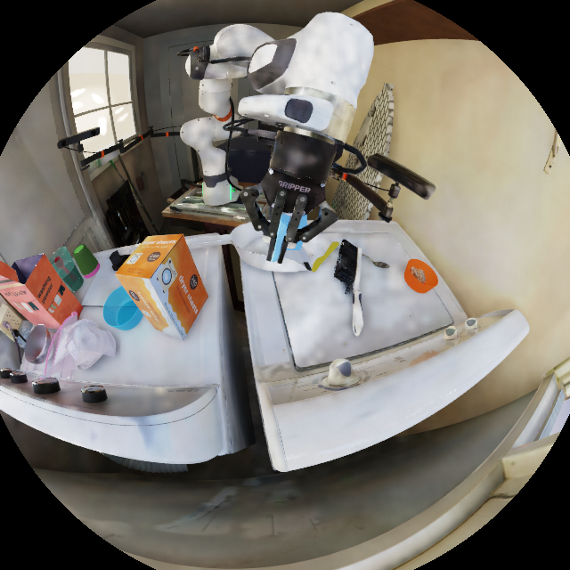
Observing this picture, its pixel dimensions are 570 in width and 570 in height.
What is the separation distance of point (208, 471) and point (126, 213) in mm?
1784

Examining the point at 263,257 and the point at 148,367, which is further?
the point at 263,257

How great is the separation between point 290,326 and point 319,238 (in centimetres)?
35.0

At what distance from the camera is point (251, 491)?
0.558 metres

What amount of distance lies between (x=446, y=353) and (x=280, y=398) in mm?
266

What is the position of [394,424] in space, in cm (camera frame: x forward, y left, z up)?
(19.2, -12.7, -16.3)

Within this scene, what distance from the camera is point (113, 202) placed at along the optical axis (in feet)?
3.437

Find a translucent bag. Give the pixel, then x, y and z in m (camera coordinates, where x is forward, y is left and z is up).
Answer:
(72, 346), at (0.296, 0.470, -0.137)

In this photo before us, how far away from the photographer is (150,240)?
0.388 m

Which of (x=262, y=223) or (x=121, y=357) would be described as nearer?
(x=262, y=223)

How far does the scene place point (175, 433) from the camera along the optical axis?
8.40 inches

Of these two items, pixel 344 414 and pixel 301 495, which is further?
pixel 301 495

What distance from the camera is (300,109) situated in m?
0.151

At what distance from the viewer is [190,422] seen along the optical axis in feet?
0.796

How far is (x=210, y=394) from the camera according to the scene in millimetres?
331

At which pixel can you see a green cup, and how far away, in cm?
[86, 261], 49.1 cm

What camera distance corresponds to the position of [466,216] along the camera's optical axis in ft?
1.755

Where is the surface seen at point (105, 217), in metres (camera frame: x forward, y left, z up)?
(1.065, 1.230, 0.461)

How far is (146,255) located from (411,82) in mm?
1187
